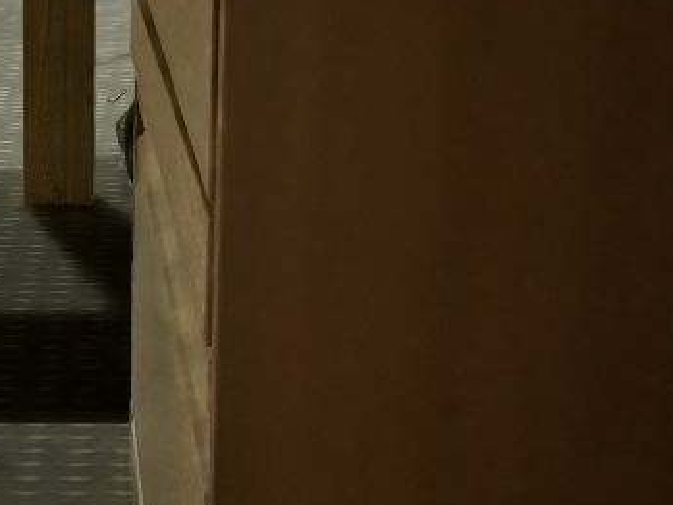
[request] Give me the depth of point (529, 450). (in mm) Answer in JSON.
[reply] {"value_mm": 709}
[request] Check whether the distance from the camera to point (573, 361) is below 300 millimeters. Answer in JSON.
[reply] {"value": false}
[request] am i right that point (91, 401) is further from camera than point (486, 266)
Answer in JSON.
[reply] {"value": true}
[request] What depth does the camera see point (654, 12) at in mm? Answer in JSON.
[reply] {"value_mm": 681}
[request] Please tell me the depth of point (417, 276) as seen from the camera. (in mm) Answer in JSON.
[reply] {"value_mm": 692}
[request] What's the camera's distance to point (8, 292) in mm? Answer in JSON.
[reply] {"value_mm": 1729}
